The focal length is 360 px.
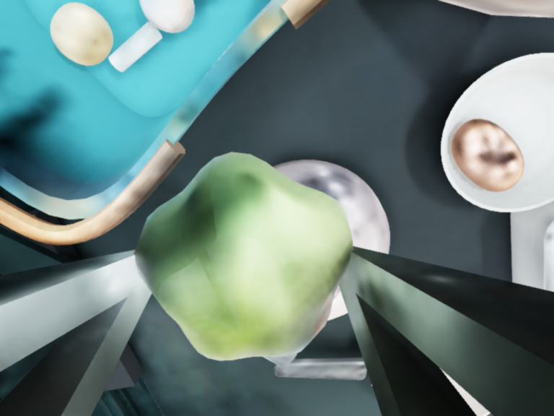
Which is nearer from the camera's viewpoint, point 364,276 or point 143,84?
point 364,276

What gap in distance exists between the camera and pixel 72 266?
0.237 feet

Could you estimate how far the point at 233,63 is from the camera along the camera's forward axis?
151mm

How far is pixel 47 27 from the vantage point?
0.248 m

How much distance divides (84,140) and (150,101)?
0.061m

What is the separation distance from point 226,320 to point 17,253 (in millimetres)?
290

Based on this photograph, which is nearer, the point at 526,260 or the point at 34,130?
the point at 34,130

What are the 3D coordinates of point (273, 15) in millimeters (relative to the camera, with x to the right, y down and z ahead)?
(-1, -77, 143)

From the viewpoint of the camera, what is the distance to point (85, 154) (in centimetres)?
21.3

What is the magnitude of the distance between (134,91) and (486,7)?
23.3cm

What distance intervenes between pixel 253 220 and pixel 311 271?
16 millimetres

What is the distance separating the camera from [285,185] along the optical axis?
0.087 meters

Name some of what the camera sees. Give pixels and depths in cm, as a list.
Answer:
- white vegetable [166, 20]: 21.4 cm
- pale yellow food [86, 32]: 21.9 cm
- brown food [488, 152]: 23.2 cm

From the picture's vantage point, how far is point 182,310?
0.248ft

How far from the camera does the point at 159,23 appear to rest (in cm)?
21.7

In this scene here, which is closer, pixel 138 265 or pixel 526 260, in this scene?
pixel 138 265

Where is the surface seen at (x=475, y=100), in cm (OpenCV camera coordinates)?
(13.4, -7.2, 24.2)

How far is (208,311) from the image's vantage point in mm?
73
